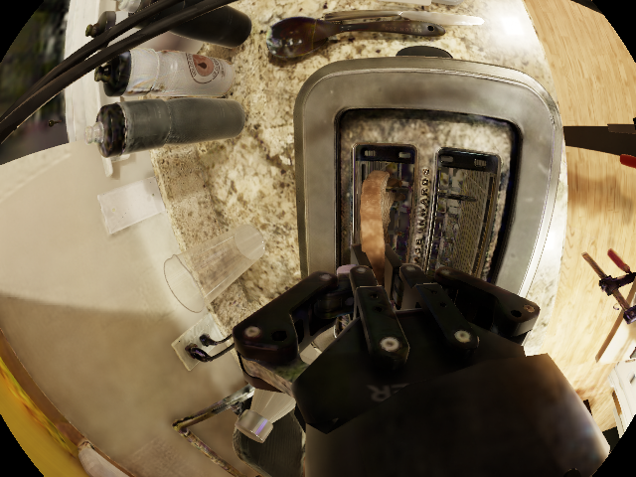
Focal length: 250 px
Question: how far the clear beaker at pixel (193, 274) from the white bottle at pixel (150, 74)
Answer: Roughly 27.9 cm in a straight line.

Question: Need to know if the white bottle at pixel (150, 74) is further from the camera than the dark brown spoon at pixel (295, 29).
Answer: no

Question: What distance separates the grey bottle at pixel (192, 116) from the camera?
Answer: The grey bottle at pixel (192, 116) sits about 27.9 cm away.

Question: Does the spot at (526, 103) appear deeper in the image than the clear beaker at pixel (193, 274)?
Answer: no

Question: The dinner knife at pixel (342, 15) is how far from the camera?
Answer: Depth: 25.0 cm.

